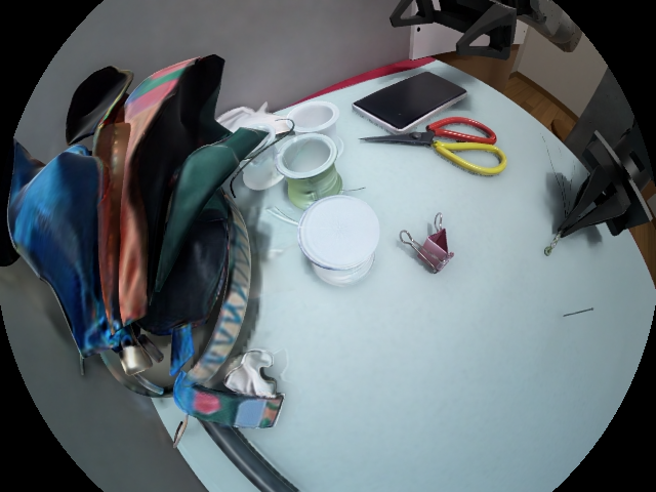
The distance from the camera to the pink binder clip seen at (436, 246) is 13.5 centimeters.
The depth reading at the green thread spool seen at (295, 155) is 18.1 centimeters.
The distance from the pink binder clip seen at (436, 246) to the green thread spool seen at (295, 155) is 13.1 centimeters.
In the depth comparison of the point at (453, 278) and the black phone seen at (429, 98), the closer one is the point at (453, 278).
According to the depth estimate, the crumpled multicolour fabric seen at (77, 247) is 5.9 centimeters from the camera.
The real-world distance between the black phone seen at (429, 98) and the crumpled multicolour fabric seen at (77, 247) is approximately 34.6 centimeters.
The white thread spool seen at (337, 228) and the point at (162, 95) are 12.2 centimeters apart.
